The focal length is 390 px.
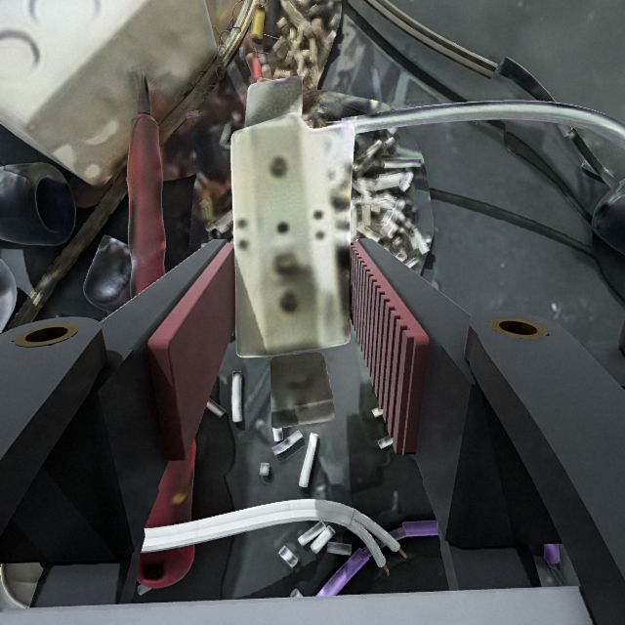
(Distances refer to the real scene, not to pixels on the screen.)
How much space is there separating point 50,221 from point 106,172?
0.037 meters

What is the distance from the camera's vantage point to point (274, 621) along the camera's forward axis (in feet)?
0.068

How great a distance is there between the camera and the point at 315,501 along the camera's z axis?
170 mm

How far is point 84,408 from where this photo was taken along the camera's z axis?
41 millimetres

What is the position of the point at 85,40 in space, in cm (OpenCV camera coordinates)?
(-8.9, -10.7, 15.5)

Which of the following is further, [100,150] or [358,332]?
[100,150]

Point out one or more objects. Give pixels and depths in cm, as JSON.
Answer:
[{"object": "purple tube", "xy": [338, 577], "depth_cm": 18.4}, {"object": "cream rectangular block", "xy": [313, 216], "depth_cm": 11.5}, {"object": "red screwdriver", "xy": [144, 161], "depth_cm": 16.7}]

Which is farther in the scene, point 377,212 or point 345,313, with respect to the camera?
point 377,212

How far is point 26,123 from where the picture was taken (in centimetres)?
15.1

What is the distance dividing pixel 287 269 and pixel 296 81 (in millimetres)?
67

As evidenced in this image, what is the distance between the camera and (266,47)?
0.709 feet

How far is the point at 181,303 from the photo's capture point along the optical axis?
0.069 m

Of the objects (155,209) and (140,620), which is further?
(155,209)

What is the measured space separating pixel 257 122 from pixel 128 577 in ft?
0.410

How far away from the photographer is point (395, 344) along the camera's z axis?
6.4 cm

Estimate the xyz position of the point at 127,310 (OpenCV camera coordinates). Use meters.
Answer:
(-0.030, 0.000, 0.064)

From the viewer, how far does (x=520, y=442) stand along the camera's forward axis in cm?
3.1

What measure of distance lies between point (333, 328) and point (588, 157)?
17.5 cm
